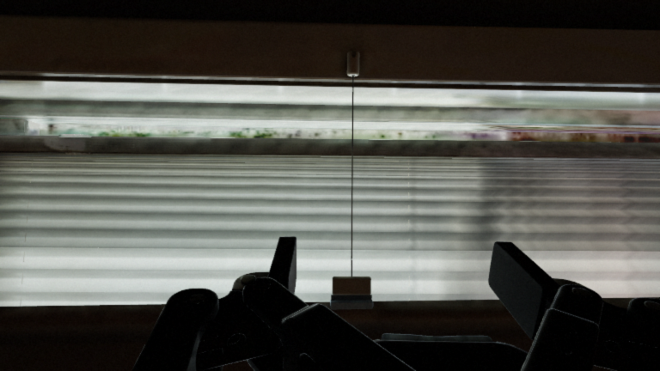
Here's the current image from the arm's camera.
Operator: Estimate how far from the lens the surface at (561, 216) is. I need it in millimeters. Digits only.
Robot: 435
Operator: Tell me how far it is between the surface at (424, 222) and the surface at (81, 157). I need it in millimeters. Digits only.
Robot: 410
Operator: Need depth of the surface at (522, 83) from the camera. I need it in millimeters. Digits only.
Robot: 388
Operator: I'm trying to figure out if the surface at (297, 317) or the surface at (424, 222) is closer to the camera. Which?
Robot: surface at (297, 317)
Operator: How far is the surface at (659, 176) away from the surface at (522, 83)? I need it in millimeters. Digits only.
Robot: 235
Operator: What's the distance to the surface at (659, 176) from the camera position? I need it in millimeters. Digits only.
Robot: 454
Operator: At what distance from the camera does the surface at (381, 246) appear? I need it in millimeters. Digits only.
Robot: 432
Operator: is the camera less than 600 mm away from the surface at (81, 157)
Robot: yes
